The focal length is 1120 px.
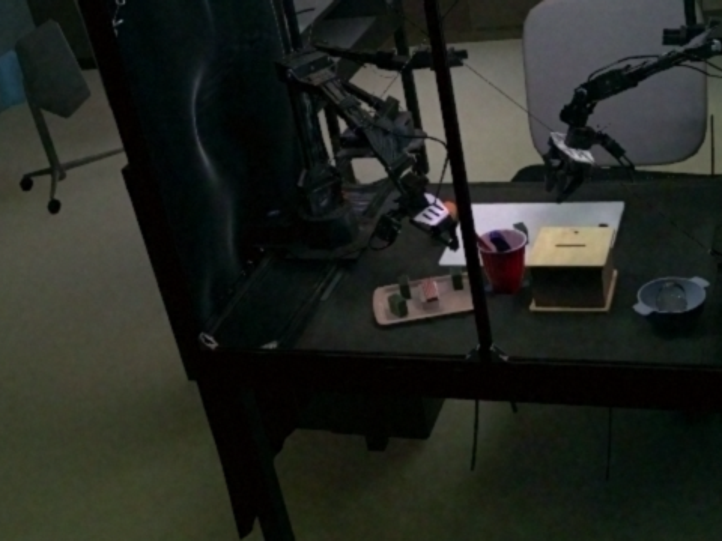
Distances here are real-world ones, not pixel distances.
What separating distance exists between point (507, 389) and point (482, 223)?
549 mm

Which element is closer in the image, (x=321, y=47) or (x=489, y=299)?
(x=489, y=299)

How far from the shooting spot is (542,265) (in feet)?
6.94

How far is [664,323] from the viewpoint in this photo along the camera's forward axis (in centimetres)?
202.4

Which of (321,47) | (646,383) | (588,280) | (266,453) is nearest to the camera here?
(646,383)

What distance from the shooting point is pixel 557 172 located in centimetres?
227.4

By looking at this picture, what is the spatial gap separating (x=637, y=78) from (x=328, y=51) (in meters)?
0.97

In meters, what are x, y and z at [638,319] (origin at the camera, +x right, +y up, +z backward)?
(0.519, -0.092, -2.098)

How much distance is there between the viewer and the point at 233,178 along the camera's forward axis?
8.329 feet

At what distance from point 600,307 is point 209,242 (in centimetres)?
81.3

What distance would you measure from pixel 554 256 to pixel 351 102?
0.51 m

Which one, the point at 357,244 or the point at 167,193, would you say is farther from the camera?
the point at 357,244

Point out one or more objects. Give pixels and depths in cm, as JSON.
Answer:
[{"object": "wooden box", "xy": [566, 274], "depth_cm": 211.6}]

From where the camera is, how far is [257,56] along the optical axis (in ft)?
8.35

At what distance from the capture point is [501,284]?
7.346 feet

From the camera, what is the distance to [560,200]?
230.6 centimetres

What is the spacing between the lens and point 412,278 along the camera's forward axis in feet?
7.82

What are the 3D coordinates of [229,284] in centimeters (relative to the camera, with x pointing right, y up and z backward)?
(-29.6, -3.2, -250.4)
